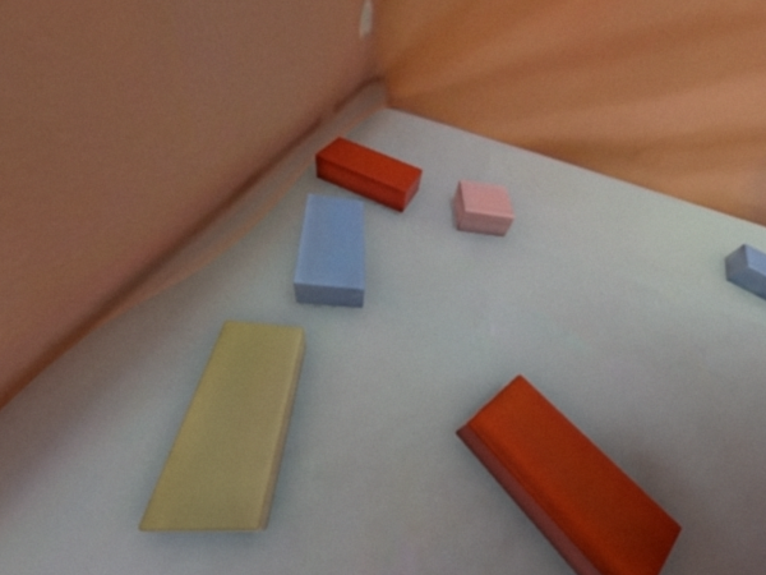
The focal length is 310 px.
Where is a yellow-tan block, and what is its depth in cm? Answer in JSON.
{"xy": [220, 429], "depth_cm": 8.7}
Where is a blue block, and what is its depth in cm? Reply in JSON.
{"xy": [341, 284], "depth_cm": 12.4}
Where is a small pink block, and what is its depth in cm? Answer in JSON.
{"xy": [495, 215], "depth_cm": 17.3}
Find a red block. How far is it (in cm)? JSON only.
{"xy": [614, 560], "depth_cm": 8.4}
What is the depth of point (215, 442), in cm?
8.5
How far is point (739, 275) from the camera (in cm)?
19.2
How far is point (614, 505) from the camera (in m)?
0.09
